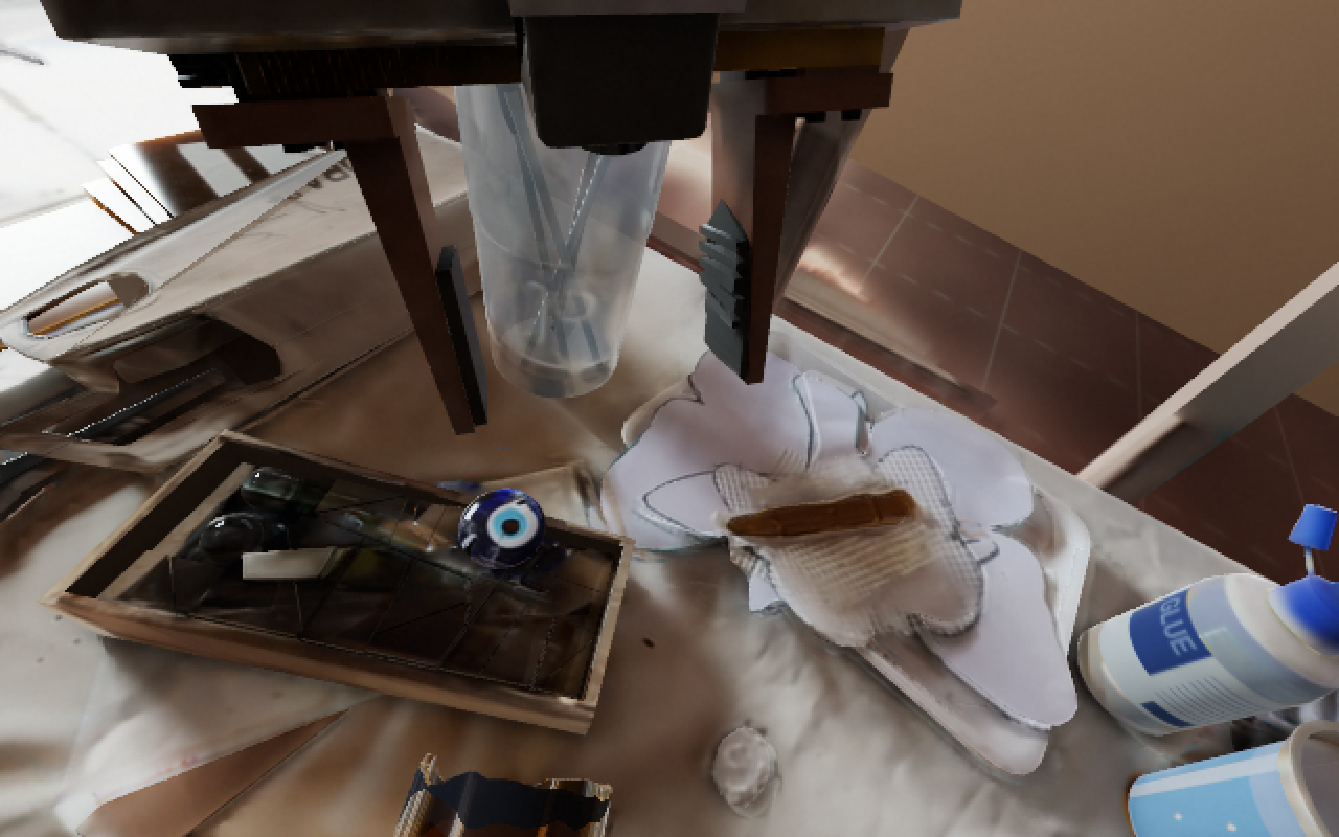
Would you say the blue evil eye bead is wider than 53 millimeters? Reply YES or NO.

NO.

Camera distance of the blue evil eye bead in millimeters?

Roughly 273 millimeters.

